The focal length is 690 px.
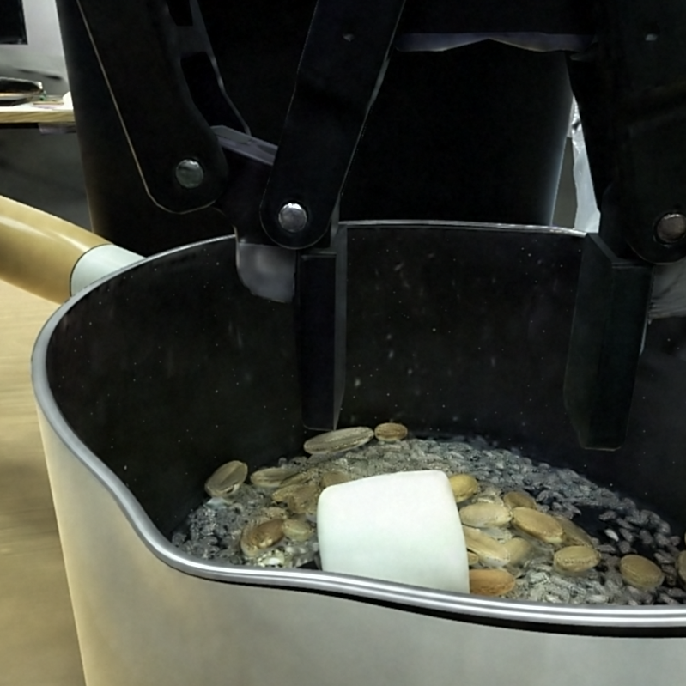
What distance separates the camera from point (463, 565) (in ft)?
0.502

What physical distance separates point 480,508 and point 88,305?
0.112m

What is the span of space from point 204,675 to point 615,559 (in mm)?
134

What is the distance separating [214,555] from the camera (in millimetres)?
180

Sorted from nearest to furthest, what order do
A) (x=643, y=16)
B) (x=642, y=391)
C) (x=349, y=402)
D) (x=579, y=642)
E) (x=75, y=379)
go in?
(x=579, y=642)
(x=643, y=16)
(x=75, y=379)
(x=642, y=391)
(x=349, y=402)

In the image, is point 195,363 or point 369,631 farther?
point 195,363

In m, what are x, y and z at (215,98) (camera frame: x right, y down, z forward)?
(-0.025, -0.047, 0.131)

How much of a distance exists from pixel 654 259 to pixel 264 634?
84mm

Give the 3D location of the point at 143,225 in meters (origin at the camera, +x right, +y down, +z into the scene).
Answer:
(-0.071, -0.042, 0.244)

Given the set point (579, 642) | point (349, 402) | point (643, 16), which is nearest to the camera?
point (579, 642)

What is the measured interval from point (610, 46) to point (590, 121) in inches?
0.92

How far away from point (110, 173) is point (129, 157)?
0.034 feet

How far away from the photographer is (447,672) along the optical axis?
0.069 meters

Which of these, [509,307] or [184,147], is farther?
[509,307]

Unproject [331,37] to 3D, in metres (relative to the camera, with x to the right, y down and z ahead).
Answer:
(-0.002, -0.045, 0.100)

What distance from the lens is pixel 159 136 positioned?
113 millimetres

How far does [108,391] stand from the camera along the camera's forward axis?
0.157 m

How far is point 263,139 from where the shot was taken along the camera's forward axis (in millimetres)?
221

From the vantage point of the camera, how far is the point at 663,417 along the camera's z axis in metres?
0.198

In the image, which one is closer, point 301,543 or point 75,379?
point 75,379

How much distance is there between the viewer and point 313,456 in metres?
0.226

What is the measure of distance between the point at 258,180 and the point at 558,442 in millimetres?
148

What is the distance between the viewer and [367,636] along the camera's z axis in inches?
2.72
